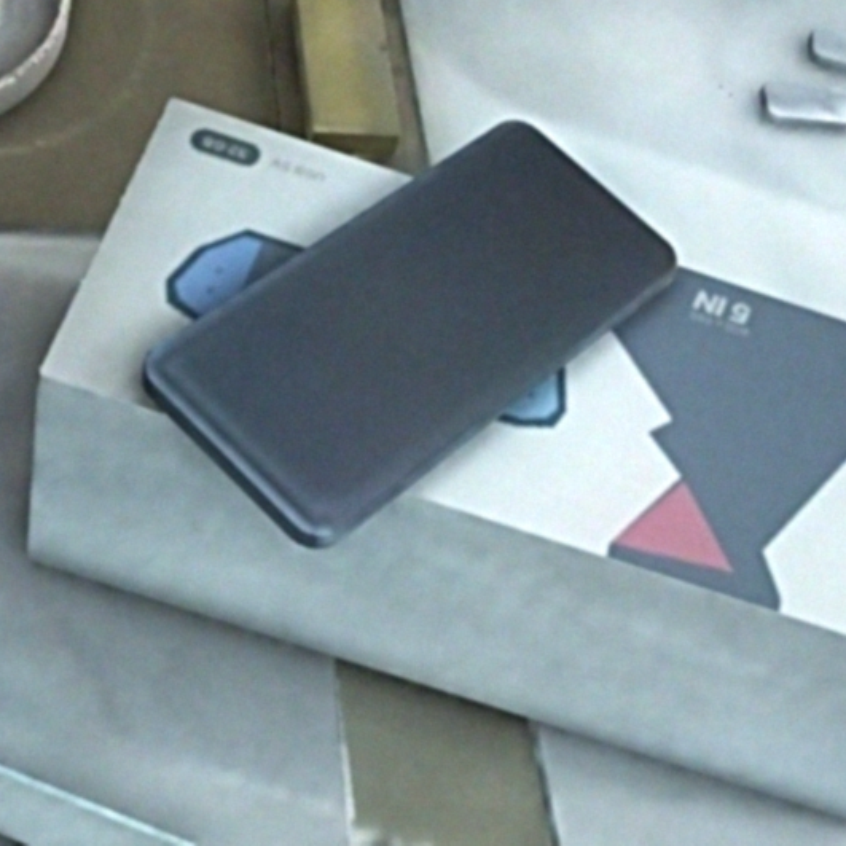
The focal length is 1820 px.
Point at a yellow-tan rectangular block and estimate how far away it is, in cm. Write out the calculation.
Position in the image: (336, 45)
Opposite edges: (299, 74), (390, 63)
Apparent size = √((390 − 299)² + (74 − 63)²) = 92 px
Real size ≈ 3.5 cm
Distance = focal length × real size / apparent size = 1820 × 3.5 / 92 = 69.2 cm
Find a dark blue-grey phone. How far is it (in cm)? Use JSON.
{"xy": [309, 434], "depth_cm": 46.6}
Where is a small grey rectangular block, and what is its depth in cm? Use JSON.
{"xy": [808, 101], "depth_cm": 73.6}
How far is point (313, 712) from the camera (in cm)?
53.9
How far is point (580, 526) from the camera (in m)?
0.48
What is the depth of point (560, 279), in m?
0.52
